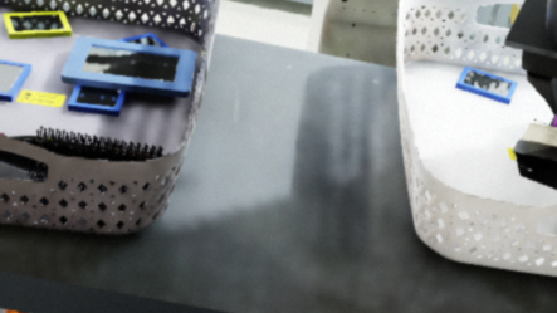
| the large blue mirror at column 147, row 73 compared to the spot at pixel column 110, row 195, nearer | The spot at pixel column 110, row 195. |
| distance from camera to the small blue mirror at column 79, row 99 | 28.9 inches. |
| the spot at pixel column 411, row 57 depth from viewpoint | 34.5 inches. |
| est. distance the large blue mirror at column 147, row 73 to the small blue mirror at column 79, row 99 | 2.6 inches. |
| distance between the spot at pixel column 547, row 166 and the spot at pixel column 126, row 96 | 13.7 inches. |
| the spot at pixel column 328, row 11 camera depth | 46.2 inches. |
